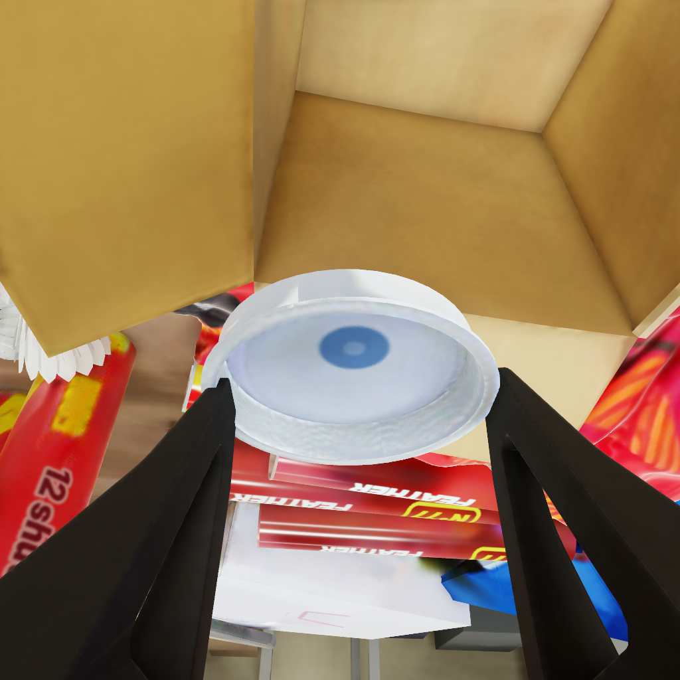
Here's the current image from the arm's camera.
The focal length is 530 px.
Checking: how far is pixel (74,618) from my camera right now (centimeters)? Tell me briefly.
The camera sees pixel (74,618) at a depth of 6.1 centimeters.

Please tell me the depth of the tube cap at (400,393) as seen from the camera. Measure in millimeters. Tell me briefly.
Relative to the camera, the tube cap at (400,393) sits at a depth of 136 millimeters.

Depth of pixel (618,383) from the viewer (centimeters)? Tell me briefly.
Looking through the camera, pixel (618,383) is about 27.6 centimeters away.

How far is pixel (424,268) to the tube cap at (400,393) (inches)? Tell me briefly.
The actual distance between pixel (424,268) and the tube cap at (400,393) is close to 3.1 inches.

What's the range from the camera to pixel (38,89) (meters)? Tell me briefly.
The camera sees pixel (38,89) at a depth of 0.096 meters.

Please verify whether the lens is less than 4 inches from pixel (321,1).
no

